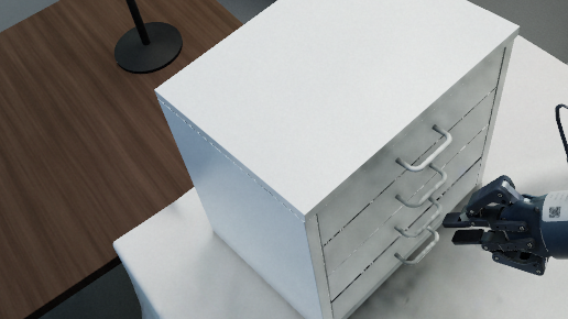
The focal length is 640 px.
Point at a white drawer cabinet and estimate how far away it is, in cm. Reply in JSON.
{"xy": [359, 154], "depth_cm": 67.8}
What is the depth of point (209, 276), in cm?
100.3
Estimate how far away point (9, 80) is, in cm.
140.2
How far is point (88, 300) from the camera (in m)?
1.851
